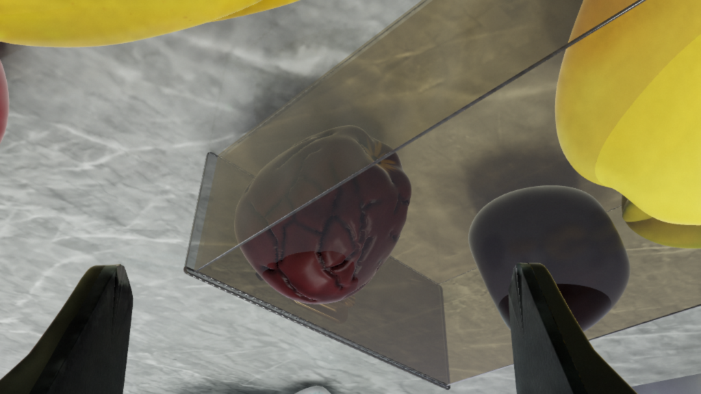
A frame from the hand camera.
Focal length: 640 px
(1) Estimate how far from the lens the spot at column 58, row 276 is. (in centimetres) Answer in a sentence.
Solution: The spot at column 58, row 276 lies at roughly 37.0 cm from the camera.
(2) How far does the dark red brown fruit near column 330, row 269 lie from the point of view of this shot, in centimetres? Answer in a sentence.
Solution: Measured from the camera, the dark red brown fruit near column 330, row 269 is 23.6 cm away.
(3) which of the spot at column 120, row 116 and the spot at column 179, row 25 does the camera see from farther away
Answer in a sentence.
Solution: Between the spot at column 179, row 25 and the spot at column 120, row 116, the one that lies farther from the camera is the spot at column 120, row 116.
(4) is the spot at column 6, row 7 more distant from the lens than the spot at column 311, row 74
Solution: Nope.
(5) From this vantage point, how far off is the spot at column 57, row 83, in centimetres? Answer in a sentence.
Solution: Measured from the camera, the spot at column 57, row 83 is 25.1 cm away.
